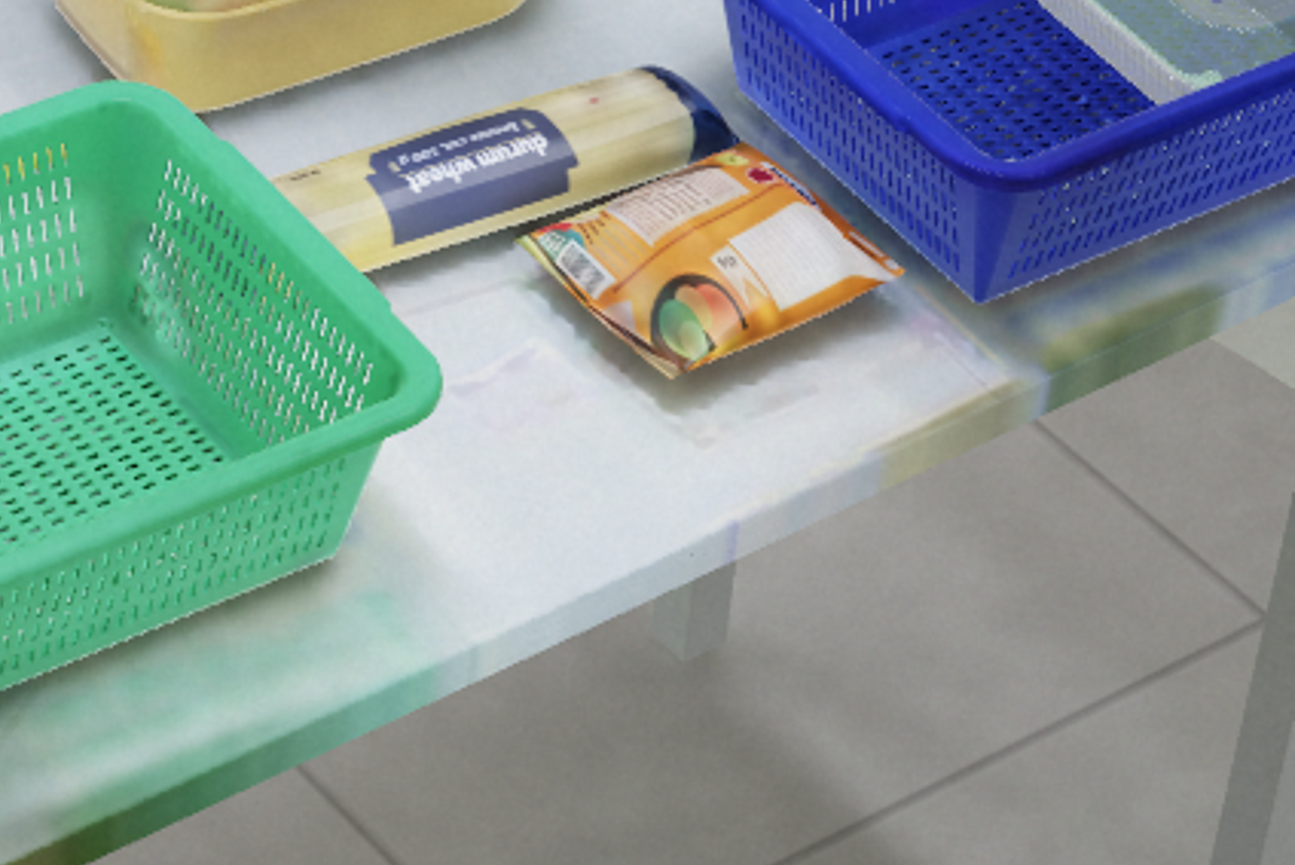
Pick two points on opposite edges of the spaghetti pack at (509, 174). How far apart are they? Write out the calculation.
Physical span ~ 5.8 cm
Endpoints: (489, 110), (524, 222)
Apparent span = sqrt((524 - 489)**2 + (222 - 110)**2) = 117 px
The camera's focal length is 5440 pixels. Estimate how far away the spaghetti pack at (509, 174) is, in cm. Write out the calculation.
Depth = focal length * physical span / apparent span = 5440 * 5.8 / 117 = 269.7 cm
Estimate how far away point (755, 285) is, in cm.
247.9
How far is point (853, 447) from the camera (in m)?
2.46
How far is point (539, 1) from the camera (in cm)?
268.7
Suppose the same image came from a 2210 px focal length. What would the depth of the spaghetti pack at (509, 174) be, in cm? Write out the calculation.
Depth = focal length * physical span / apparent span = 2210 * 5.8 / 117 = 109.6 cm
